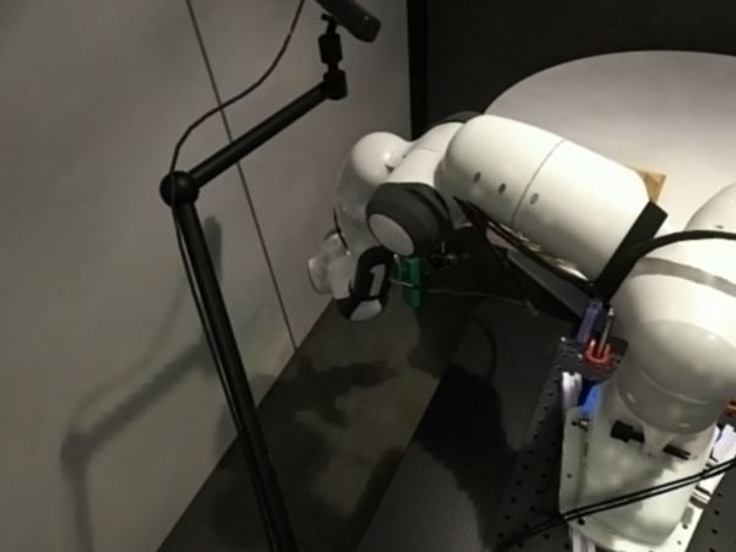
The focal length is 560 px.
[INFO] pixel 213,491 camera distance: 1.66 m
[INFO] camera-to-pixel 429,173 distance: 0.65 m
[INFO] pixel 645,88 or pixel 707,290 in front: pixel 707,290
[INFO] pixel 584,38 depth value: 1.85 m
